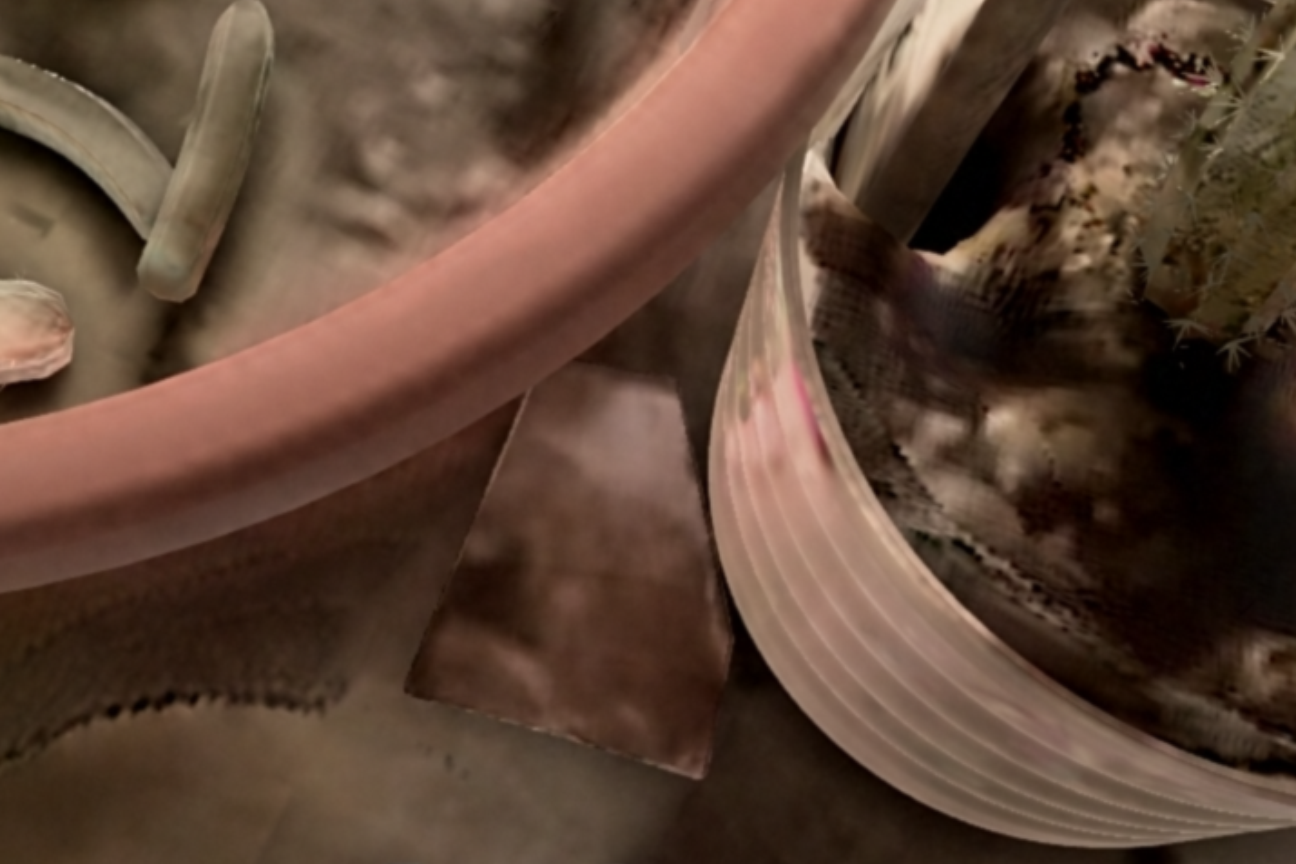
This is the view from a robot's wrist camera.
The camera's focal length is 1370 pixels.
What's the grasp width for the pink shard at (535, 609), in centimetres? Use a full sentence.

To fit around the pink shard at (535, 609), the fingers should spread 3.1 centimetres.

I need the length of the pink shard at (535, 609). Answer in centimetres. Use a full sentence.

The length of the pink shard at (535, 609) is about 4.6 centimetres.

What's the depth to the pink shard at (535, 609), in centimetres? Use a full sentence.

Seen from the camera, the pink shard at (535, 609) lies at a depth of 16.1 centimetres.

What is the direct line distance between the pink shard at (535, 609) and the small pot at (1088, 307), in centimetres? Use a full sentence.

Taking depth into account, the pink shard at (535, 609) and the small pot at (1088, 307) are 7.0 centimetres apart.

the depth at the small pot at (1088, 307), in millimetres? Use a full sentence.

In this image, the depth of the small pot at (1088, 307) is roughly 121 millimetres.

